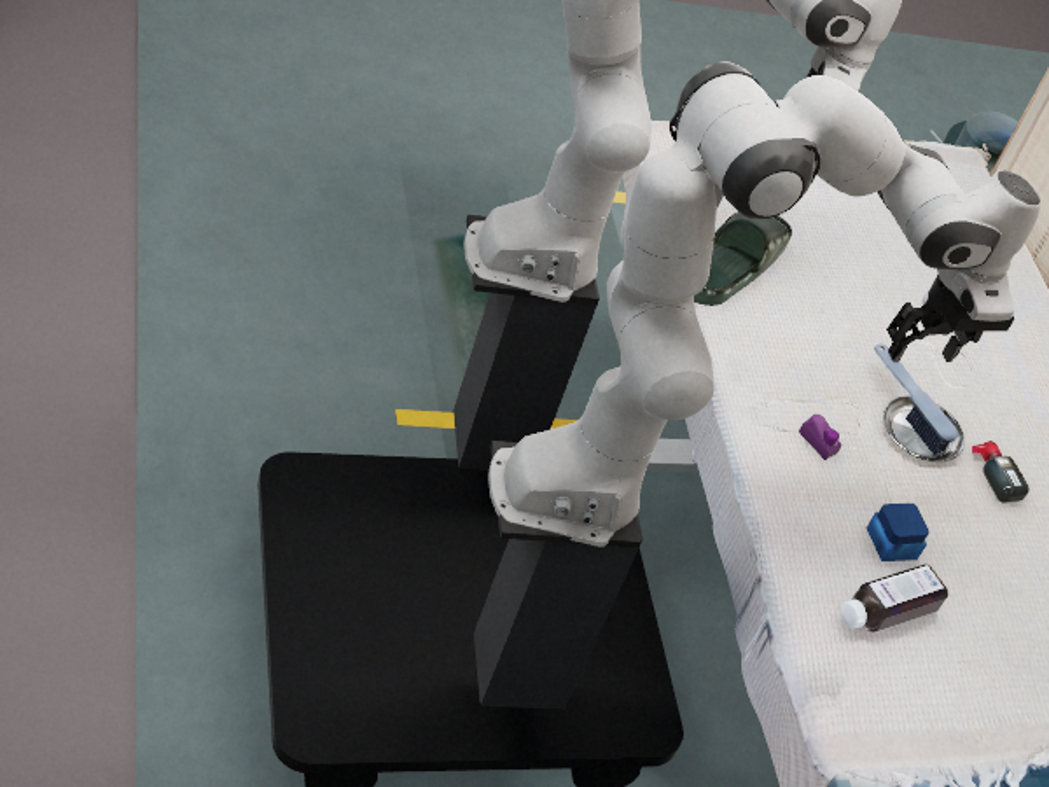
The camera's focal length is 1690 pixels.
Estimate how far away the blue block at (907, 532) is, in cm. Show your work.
Actual size: about 9.2 cm
Endpoints: (869, 532), (929, 532)
Size in the image = 929 - 869 = 60 px
Depth = focal length * actual size / size in the image = 1690 * 9.2 / 60 = 259.1 cm
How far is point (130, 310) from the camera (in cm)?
345.8
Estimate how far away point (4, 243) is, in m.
3.49
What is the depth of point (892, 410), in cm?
277.8
